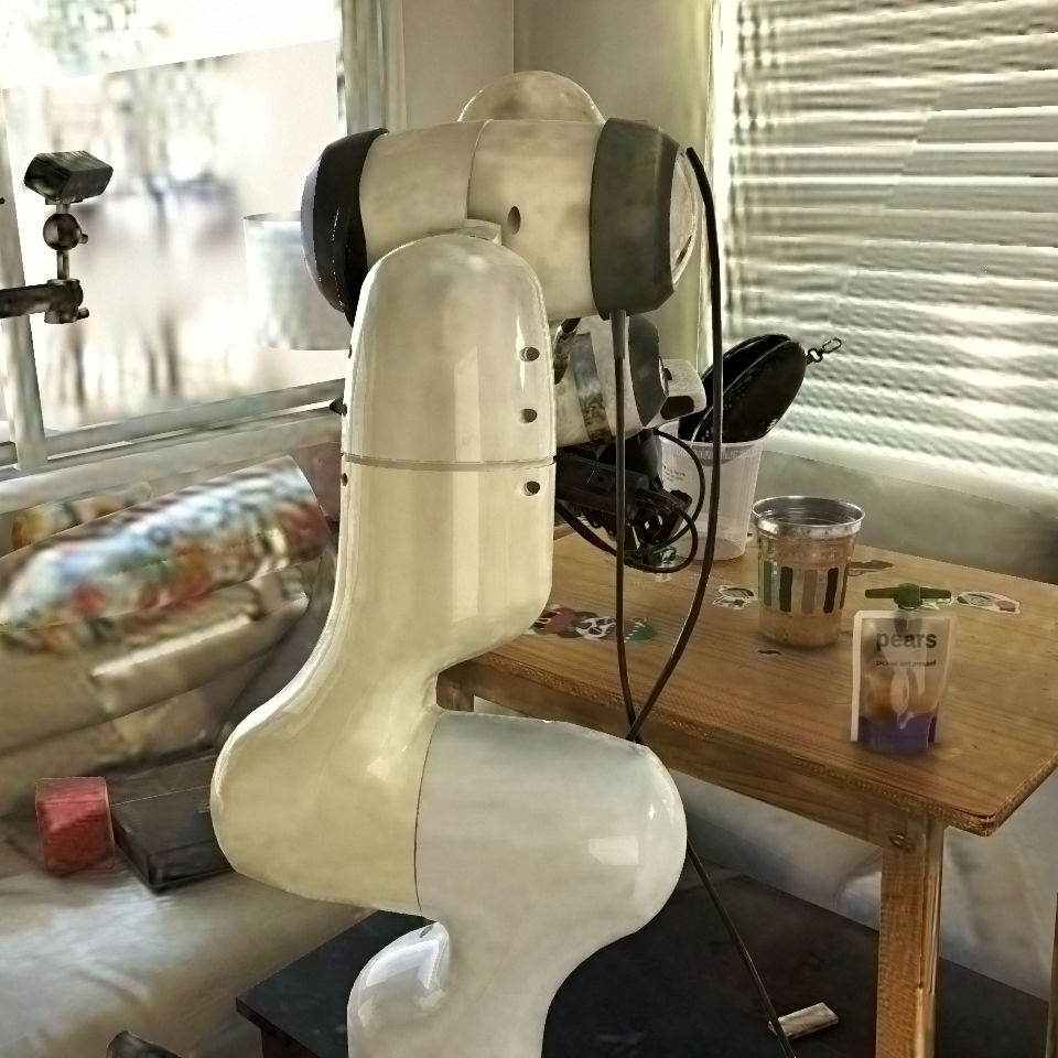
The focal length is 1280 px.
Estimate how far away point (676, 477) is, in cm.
138.8
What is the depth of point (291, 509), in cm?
242.7
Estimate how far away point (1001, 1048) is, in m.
1.426
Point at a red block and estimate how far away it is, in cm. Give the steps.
Pixel: (72, 801)
Edges: (73, 778), (76, 870)
Span in the image = sqrt((76 - 73)^2 + (870 - 778)^2) = 92 px
Physical span: about 13.8 cm
Distance = focal length * physical span / span in the image = 1280 * 13.8 / 92 = 192.0 cm
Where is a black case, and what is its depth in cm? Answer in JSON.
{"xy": [760, 369], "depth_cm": 133.1}
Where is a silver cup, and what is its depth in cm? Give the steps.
Pixel: (805, 547)
Edges: (808, 495), (808, 646)
Span in the image = 646 - 495 = 151 px
Physical span: about 14.6 cm
Distance = focal length * physical span / span in the image = 1280 * 14.6 / 151 = 123.8 cm
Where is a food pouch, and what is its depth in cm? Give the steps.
Pixel: (920, 652)
Edges: (853, 676), (948, 685)
Span in the image = sqrt((948 - 853)^2 + (685 - 676)^2) = 95 px
Physical span: about 7.1 cm
Distance = focal length * physical span / span in the image = 1280 * 7.1 / 95 = 95.7 cm
